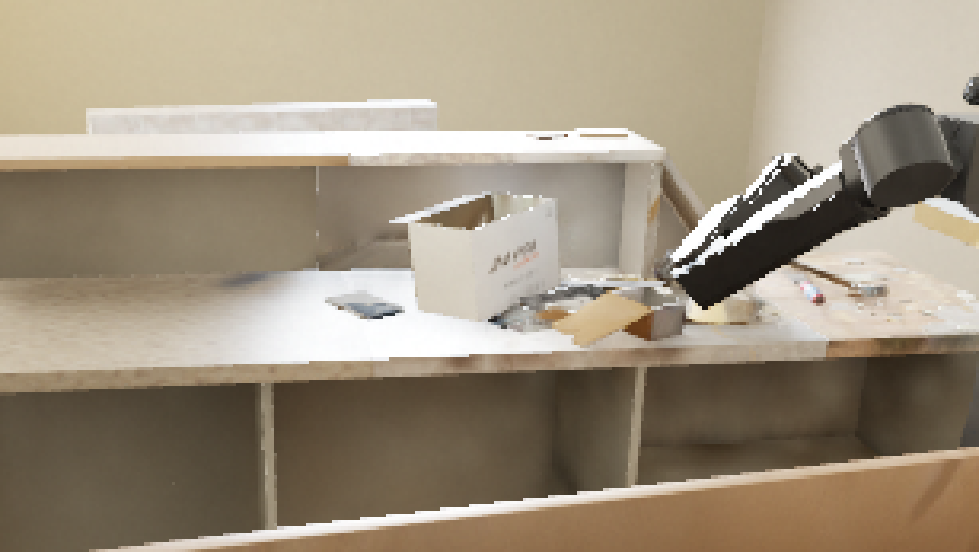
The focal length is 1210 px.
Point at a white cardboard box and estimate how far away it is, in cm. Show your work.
Pixel: (518, 244)
Edge pixels: (411, 275), (557, 236)
Size in pixels = √((557 − 411)² + (275 − 236)²) = 151 px
Actual size ≈ 30.4 cm
Depth = focal length × actual size / size in pixels = 1210 × 30.4 / 151 = 243.6 cm
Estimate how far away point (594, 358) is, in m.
2.225
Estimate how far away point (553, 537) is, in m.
0.998
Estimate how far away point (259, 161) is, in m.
2.363
